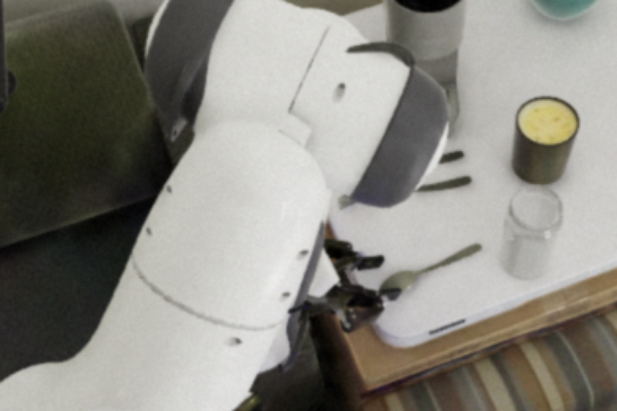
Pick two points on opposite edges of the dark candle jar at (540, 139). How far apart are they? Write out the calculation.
True size ≈ 8.5 cm
Opposite edges: (513, 136), (574, 144)
Size in the image = √((574 - 513)² + (144 - 136)²) = 62 px
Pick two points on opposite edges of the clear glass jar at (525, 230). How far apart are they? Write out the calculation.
True size ≈ 7.1 cm
Opposite edges: (503, 224), (556, 239)
Size in the image = √((556 - 503)² + (239 - 224)²) = 55 px
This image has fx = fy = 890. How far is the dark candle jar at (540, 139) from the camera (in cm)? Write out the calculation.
Distance = focal length · true size / size in the image = 890 · 8.5 / 62 = 122.0 cm
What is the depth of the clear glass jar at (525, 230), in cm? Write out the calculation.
Distance = focal length · true size / size in the image = 890 · 7.1 / 55 = 114.9 cm
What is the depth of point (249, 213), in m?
0.524
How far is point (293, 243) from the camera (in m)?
0.545
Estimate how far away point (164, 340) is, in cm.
55.0
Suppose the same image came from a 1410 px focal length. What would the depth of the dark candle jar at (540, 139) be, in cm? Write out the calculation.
Distance = focal length · true size / size in the image = 1410 · 8.5 / 62 = 193.3 cm
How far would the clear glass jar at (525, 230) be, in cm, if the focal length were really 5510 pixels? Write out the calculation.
Distance = focal length · true size / size in the image = 5510 · 7.1 / 55 = 711.3 cm
